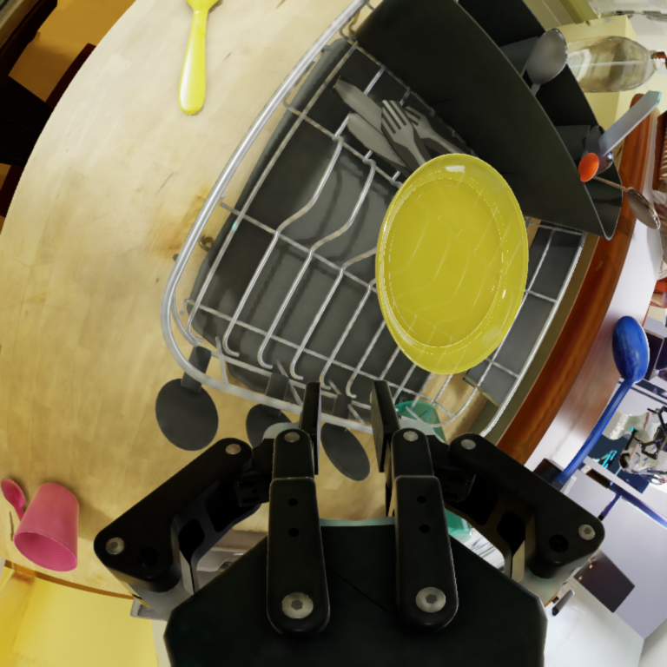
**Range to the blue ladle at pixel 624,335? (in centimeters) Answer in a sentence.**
In this image, the depth of the blue ladle at pixel 624,335 is roughly 27.5 cm.

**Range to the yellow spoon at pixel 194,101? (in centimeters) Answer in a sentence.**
In this image, the depth of the yellow spoon at pixel 194,101 is roughly 20.1 cm.

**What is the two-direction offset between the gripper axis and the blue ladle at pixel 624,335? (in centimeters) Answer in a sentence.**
The sideways and vertical offset from the gripper's axis to the blue ladle at pixel 624,335 is 33.4 cm right and 2.2 cm down.

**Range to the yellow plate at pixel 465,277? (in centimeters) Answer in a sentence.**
In this image, the depth of the yellow plate at pixel 465,277 is roughly 27.6 cm.

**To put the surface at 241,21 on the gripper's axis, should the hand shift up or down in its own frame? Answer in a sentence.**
For pointing at the surface at 241,21, the required vertical shift in the gripper frame is up.

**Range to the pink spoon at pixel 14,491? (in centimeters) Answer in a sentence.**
In this image, the depth of the pink spoon at pixel 14,491 is roughly 22.6 cm.

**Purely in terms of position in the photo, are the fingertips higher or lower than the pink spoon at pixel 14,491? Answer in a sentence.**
The fingertips are higher in the photo.

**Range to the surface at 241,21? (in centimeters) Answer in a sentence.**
In this image, the depth of the surface at 241,21 is roughly 18.6 cm.

